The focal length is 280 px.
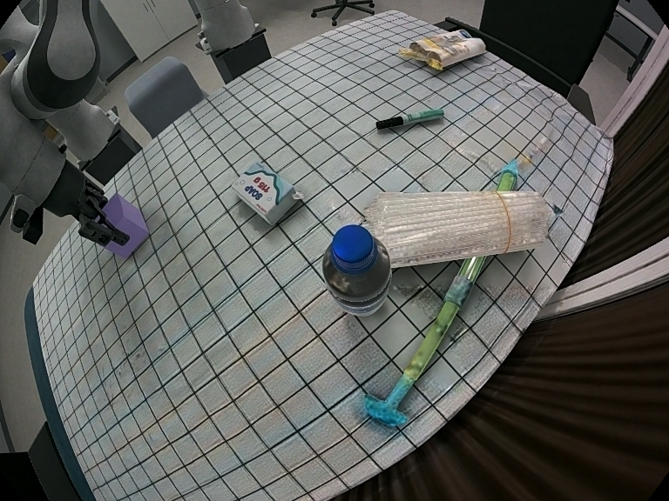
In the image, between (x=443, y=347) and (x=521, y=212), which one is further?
(x=443, y=347)

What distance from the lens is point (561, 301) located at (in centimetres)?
31.6

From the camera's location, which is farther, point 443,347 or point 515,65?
point 515,65

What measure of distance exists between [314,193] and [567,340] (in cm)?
39.1

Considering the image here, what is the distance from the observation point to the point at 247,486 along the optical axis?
0.813 feet

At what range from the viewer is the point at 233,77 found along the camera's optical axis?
667mm

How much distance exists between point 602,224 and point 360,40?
2.095 ft

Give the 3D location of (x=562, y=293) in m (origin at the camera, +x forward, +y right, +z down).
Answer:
(0.323, 0.353, 0.067)

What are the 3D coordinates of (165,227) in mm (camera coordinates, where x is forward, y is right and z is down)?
(396, -280, -38)

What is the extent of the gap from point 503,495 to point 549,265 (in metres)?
0.291

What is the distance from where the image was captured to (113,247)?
1.160ft

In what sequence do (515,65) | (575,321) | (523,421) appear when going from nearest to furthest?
(523,421) < (575,321) < (515,65)

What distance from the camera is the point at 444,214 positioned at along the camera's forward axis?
0.277 m

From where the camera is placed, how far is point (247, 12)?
1.828 feet

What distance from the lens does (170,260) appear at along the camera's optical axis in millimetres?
373

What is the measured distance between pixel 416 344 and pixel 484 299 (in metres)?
0.101

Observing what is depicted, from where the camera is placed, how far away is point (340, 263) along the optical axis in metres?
0.176
